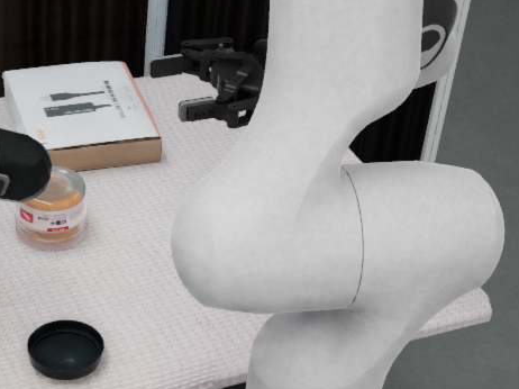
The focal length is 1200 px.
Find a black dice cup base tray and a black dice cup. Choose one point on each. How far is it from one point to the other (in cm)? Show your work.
Black dice cup base tray: pixel (67, 362), depth ~ 126.5 cm
Black dice cup: pixel (24, 184), depth ~ 120.5 cm
Difference across the image ~ 19.0 cm
Depth difference = 126.5 - 120.5 = 6.0 cm
Straight-line distance = sqrt(difference across the image**2 + depth difference**2) = sqrt(19.0**2 + 6.0**2) = 19.9 cm
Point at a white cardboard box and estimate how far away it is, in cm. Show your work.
Pixel: (82, 98)
Edge pixels: (14, 124), (149, 109)
Size in pixels = sqrt((149 - 14)**2 + (124 - 109)**2) = 136 px
True size ~ 18.4 cm
Depth = focal length * true size / size in pixels = 1200 * 18.4 / 136 = 162.4 cm
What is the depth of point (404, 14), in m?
0.828
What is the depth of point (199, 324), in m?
1.336
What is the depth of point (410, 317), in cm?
90.0
